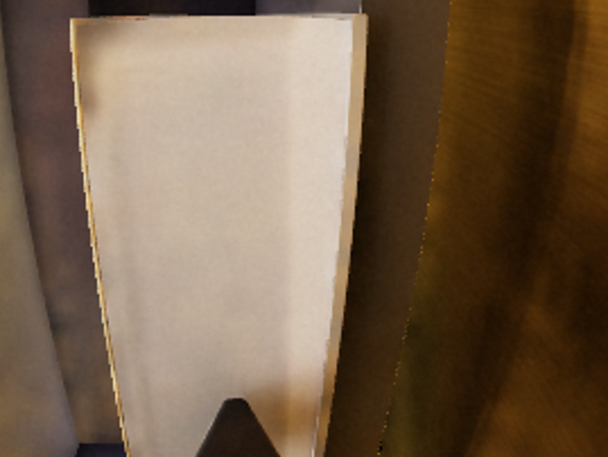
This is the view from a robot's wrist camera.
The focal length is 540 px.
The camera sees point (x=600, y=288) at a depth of 8.2 inches.
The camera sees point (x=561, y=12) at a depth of 9.0 inches.
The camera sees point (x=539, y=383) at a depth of 9.8 inches.
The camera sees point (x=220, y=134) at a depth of 3.4 inches.
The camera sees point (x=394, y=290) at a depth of 4.2 inches.
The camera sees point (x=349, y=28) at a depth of 3.2 inches.
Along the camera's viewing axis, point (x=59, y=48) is 13.8 inches out.
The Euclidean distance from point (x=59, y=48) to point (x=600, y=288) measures 14.4 inches.
